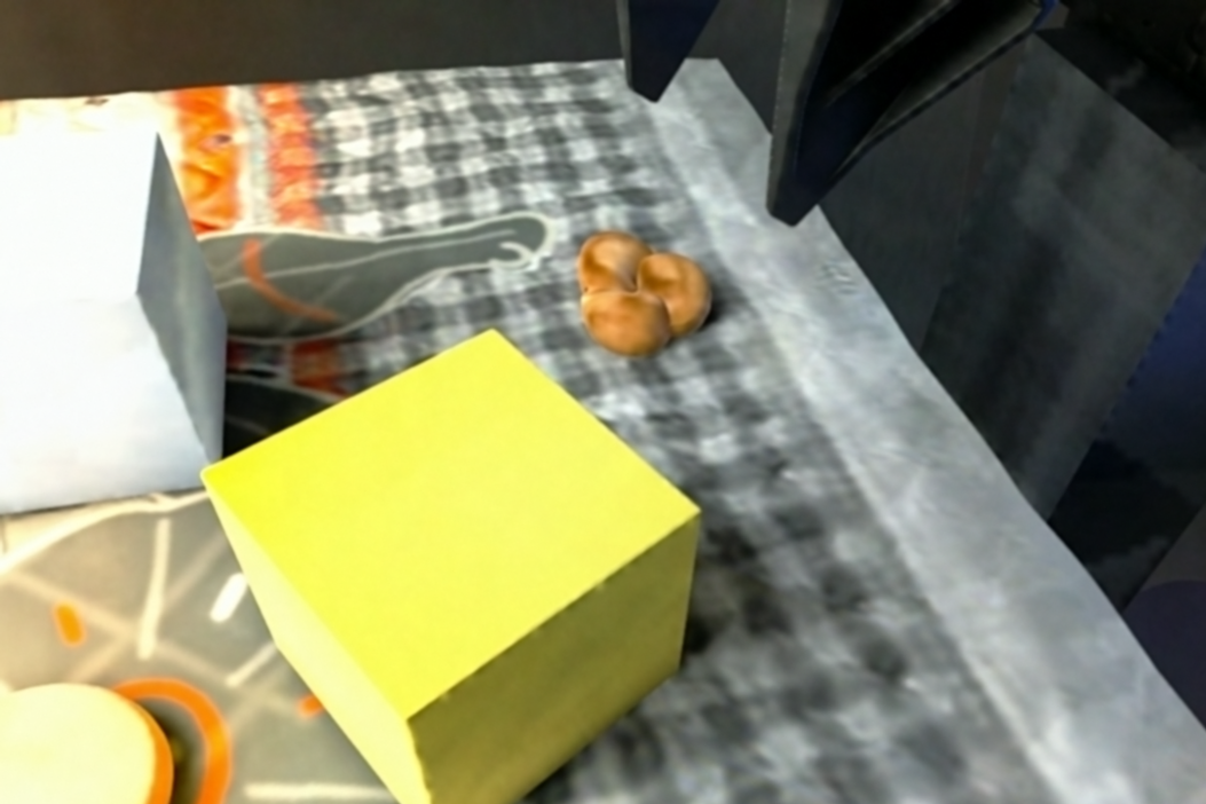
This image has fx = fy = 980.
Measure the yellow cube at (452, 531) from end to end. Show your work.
Actual size ≈ 8.1 cm
Edges: (349, 399), (606, 728)
Apparent size = √((606 − 349)² + (728 − 399)²) = 417 px
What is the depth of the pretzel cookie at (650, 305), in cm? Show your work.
Actual size ≈ 4.0 cm
Edges: (578, 276), (700, 325)
Apparent size = √((700 − 578)² + (325 − 276)²) = 131 px
Distance from the camera = focal length × actual size ÷ apparent size = 980 × 4.0 ÷ 131 = 29.9 cm
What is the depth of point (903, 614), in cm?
23.2
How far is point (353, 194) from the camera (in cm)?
31.7
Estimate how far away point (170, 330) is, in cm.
21.0
